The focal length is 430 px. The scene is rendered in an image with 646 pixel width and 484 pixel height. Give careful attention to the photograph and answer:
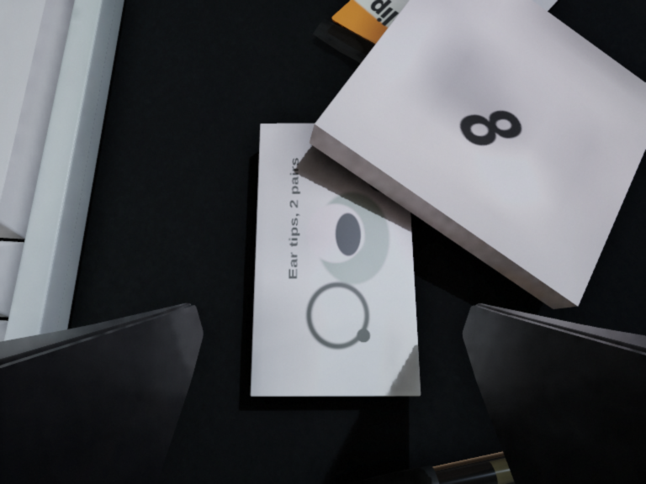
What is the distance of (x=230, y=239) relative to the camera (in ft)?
0.490

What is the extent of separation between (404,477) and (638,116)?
14.0 centimetres

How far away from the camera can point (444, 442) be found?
0.437 feet

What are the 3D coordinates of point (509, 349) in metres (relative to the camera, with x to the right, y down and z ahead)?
(0.037, 0.021, 0.084)

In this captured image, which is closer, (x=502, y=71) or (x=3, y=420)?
(x=3, y=420)

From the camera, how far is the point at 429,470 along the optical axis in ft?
0.408

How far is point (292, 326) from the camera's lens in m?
0.127

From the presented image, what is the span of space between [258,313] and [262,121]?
0.245 ft

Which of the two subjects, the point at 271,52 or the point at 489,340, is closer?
the point at 489,340

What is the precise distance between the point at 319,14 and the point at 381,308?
0.399 feet

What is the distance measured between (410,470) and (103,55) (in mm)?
173

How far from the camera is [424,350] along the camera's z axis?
14.0cm

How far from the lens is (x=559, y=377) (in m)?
0.067

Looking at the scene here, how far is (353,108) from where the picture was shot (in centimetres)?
12.5

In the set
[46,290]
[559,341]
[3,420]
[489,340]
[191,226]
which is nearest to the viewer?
[3,420]

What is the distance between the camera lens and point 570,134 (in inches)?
5.41

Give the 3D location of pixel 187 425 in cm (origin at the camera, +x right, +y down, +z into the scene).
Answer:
(-4.3, 5.8, 13.5)

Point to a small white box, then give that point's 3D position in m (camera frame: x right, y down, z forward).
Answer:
(363, 333), at (0.012, 0.027, 0.126)
